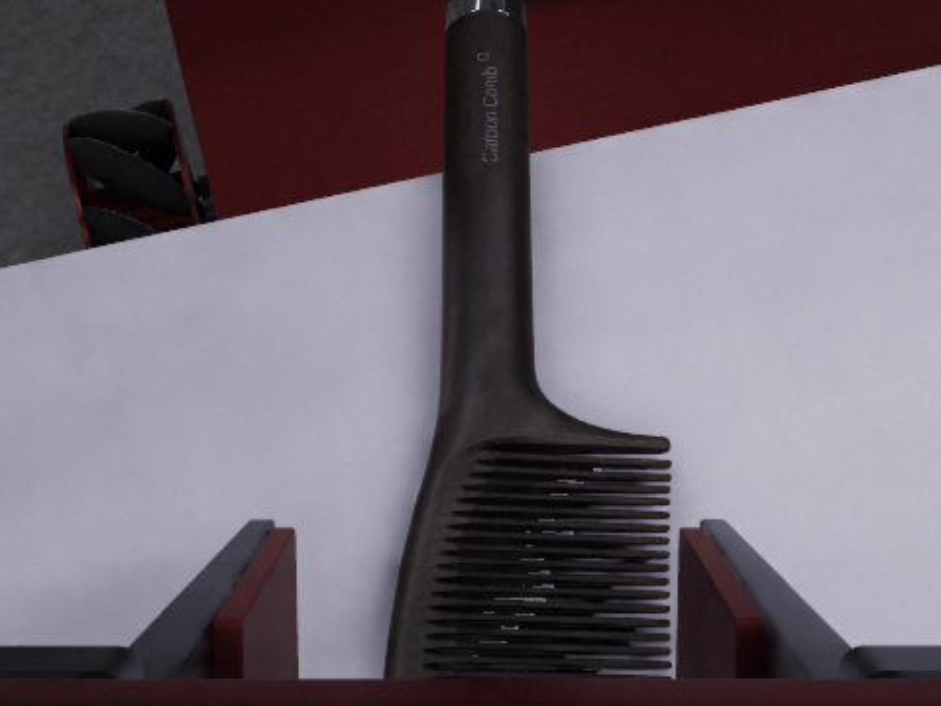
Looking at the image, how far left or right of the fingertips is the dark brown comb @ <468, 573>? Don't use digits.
Three millimetres to the left.

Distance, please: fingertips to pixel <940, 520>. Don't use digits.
One hundred nineteen millimetres.

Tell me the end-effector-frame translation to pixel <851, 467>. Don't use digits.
Seventy-three millimetres to the right, two millimetres up, eighty-seven millimetres forward.

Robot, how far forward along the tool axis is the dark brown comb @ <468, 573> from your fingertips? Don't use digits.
Sixty-two millimetres.

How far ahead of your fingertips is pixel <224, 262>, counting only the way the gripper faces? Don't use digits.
One hundred sixteen millimetres.

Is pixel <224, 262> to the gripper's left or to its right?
Left.

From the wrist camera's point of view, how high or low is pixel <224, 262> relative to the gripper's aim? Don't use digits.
Forty-one millimetres up.

